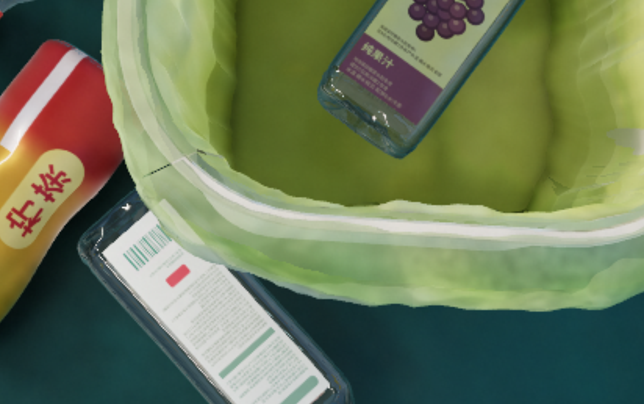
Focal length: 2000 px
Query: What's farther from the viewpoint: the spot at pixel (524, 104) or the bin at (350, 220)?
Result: the spot at pixel (524, 104)
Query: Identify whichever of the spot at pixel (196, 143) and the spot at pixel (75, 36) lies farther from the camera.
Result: the spot at pixel (75, 36)
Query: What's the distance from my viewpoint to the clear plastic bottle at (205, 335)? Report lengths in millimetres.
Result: 917 millimeters
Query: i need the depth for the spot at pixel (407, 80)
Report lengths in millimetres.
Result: 925 millimeters
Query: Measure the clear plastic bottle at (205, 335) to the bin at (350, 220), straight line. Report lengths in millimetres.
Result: 248 millimeters
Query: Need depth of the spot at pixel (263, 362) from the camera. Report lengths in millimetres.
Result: 916 millimeters
